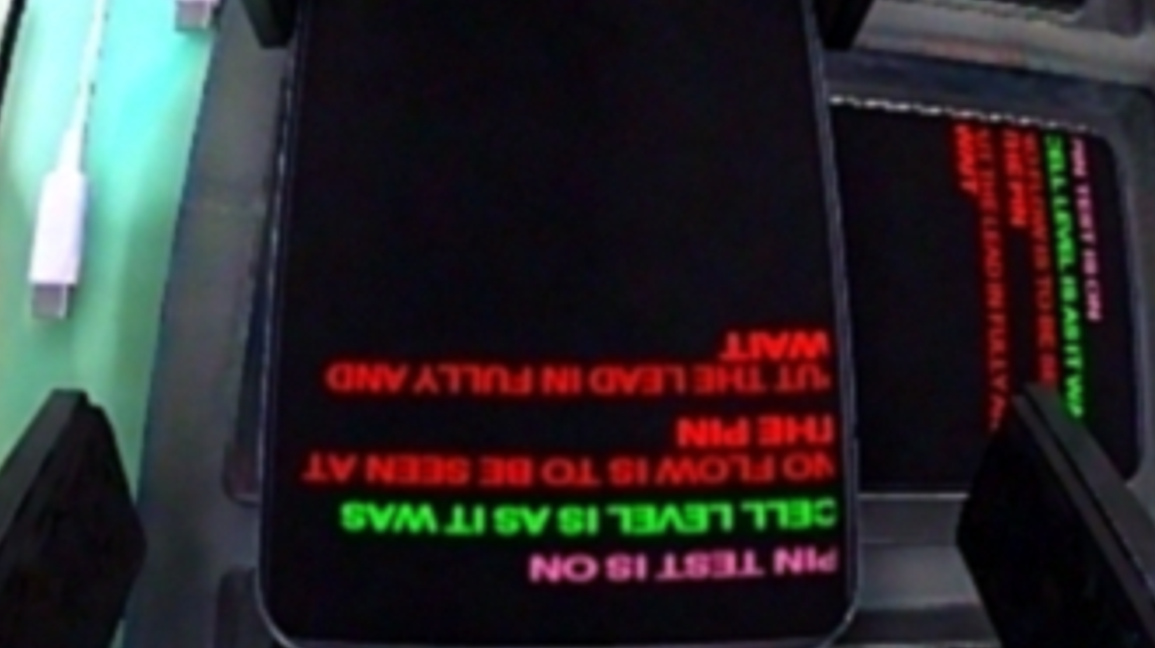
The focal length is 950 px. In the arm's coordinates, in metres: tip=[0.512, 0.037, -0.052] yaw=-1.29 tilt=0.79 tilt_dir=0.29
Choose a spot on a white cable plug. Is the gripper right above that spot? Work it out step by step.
White cable plug: pixel (64, 236)
Where the gripper would land: (556, 495)
Error right in the picture ≈ -0.095 m
Error up in the picture ≈ 0.047 m
Picture right, in the arm's axes = (cos(yaw), sin(yaw)) = (cos(-1.29), sin(-1.29)) = (0.277, -0.961)
Picture up, in the arm's axes = (-sin(yaw), cos(yaw)) = (0.961, 0.277)
Move = error right × picture right + error up × picture up = -0.095 × (0.277, -0.961) + 0.047 × (0.961, 0.277) = (0.019, 0.104) m
Target = tip + move = (0.512, 0.037) + (0.019, 0.104) = (0.531, 0.141) m
Length of the move = √(0.019² + 0.104²) = 0.106 m
Lined up (within 0.02 m)? 0.106 ≥ 0.02, so no
